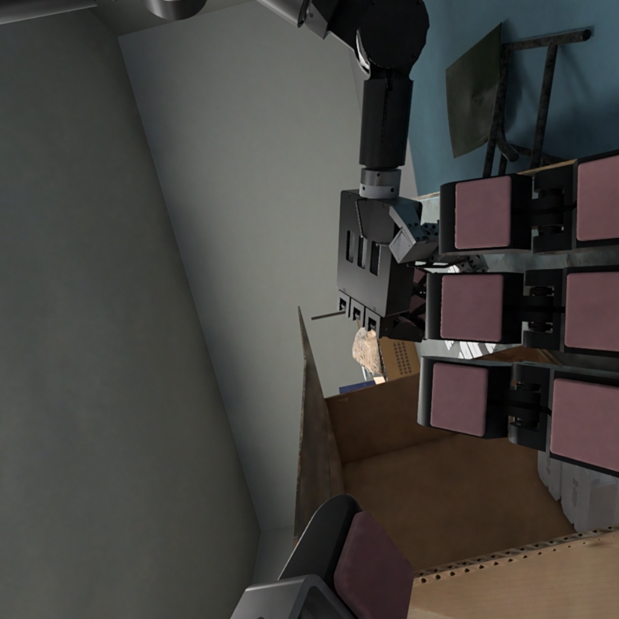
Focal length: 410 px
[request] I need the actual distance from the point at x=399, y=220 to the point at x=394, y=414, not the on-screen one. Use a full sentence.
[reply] Between the point at x=399, y=220 and the point at x=394, y=414, the distance is 0.246 m.
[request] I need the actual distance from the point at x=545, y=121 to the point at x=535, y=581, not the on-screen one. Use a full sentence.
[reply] Between the point at x=545, y=121 and the point at x=535, y=581, the distance is 1.594 m.
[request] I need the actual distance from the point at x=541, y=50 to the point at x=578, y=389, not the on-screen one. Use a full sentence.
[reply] Between the point at x=541, y=50 and the point at x=578, y=389, the distance is 1.901 m.
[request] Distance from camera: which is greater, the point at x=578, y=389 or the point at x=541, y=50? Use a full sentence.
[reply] Depth comparison of the point at x=578, y=389 and the point at x=541, y=50: the farther is the point at x=541, y=50.
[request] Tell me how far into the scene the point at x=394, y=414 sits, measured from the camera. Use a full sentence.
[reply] From the viewpoint of this photo, the point at x=394, y=414 is 0.518 m away.
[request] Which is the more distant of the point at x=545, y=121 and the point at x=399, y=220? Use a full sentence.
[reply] Of the point at x=545, y=121 and the point at x=399, y=220, the one farther from the camera is the point at x=545, y=121.
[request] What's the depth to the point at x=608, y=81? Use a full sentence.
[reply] Seen from the camera, the point at x=608, y=81 lies at a depth of 1.258 m.
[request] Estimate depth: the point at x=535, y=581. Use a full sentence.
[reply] The point at x=535, y=581 appears at a camera distance of 0.176 m.
